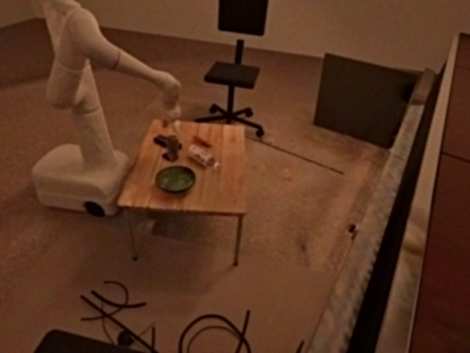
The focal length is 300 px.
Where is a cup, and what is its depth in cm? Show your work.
Pixel: (170, 139)
Edges: (171, 135), (175, 158)
Size in pixels = sqrt((175 - 171)^2 + (158 - 135)^2) = 23 px
Actual size: about 12.7 cm
Depth = focal length * actual size / size in pixels = 300 * 12.7 / 23 = 165.7 cm
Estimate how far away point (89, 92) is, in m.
1.490
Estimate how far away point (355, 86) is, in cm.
260.1
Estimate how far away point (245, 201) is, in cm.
142.7
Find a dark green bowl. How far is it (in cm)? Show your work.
Pixel: (185, 178)
Edges: (155, 180), (195, 180)
Size in pixels = 195 - 155 = 40 px
Actual size: about 19.0 cm
Depth = focal length * actual size / size in pixels = 300 * 19.0 / 40 = 142.5 cm
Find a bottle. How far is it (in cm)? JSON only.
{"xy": [207, 158], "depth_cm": 156.6}
